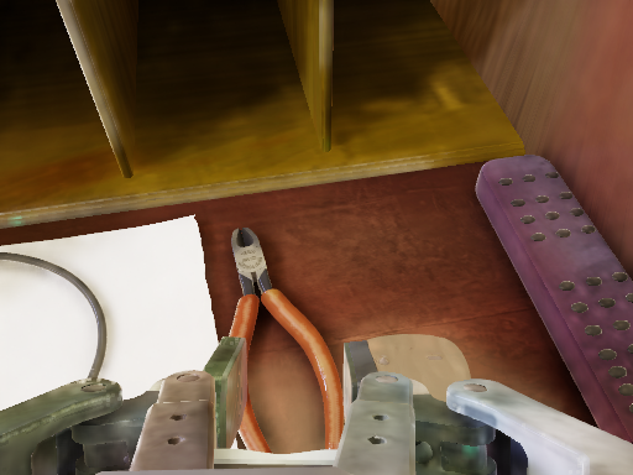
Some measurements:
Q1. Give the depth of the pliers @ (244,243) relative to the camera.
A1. In camera coordinates, the pliers @ (244,243) have a depth of 29.3 cm.

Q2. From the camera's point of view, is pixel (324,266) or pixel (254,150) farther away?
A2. Of pixel (254,150) and pixel (324,266), the more distant from the viewpoint is pixel (254,150).

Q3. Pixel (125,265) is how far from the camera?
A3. Measured from the camera, pixel (125,265) is 28.4 cm away.

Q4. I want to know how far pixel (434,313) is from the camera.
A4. Along the camera's viewing axis, pixel (434,313) is 26.9 cm out.

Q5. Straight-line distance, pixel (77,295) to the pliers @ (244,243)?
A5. The pliers @ (244,243) lie at a distance from pixel (77,295) of about 8.7 cm.

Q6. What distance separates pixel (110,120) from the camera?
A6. In this image, the depth of pixel (110,120) is roughly 29.1 cm.

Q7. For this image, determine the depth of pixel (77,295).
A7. The picture puts pixel (77,295) at a depth of 27.3 cm.

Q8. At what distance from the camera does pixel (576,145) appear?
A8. The depth at pixel (576,145) is 29.0 cm.

